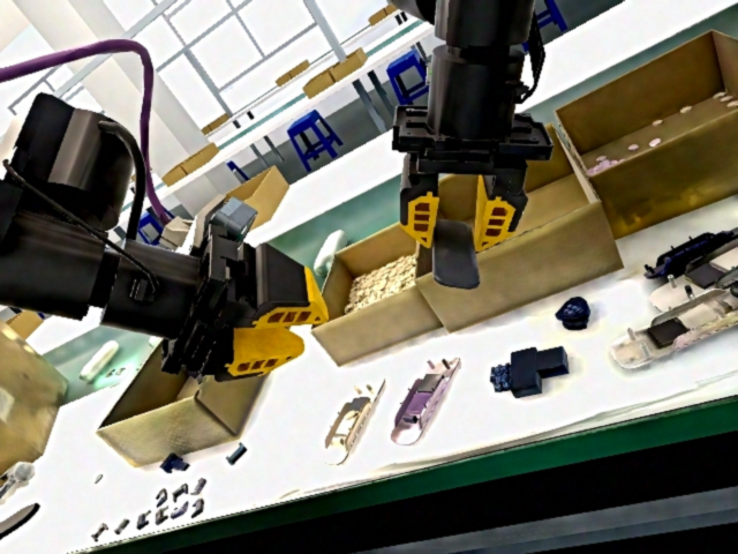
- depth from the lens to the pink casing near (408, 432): 429 mm
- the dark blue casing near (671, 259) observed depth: 397 mm
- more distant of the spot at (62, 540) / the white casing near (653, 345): the spot at (62, 540)
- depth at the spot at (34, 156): 296 mm
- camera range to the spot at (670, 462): 1091 mm
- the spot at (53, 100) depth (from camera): 314 mm
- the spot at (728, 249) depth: 393 mm
